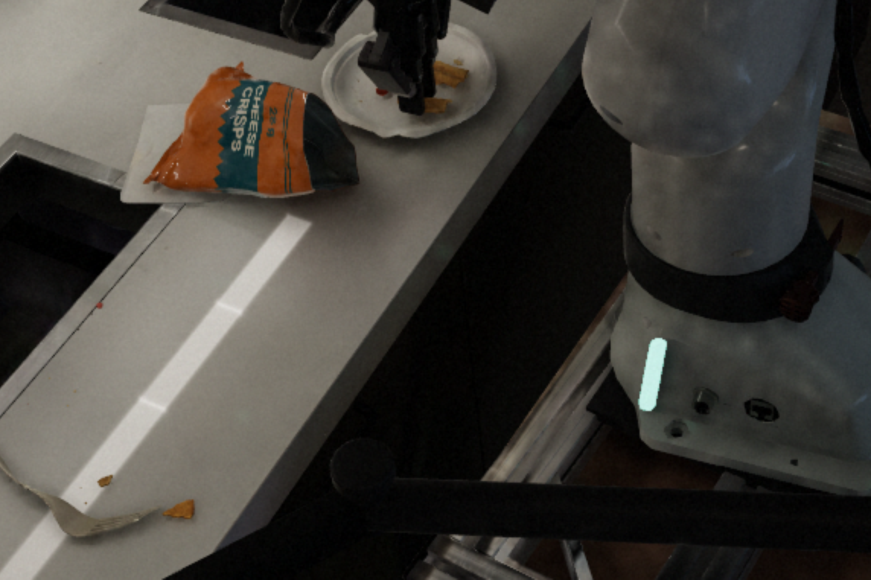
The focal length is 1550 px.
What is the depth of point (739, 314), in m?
0.964
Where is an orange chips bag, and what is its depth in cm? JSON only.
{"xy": [261, 157], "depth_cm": 119.6}
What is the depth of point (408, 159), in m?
1.254
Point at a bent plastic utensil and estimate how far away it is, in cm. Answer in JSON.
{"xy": [95, 525], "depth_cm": 103.3}
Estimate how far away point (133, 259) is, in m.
1.206
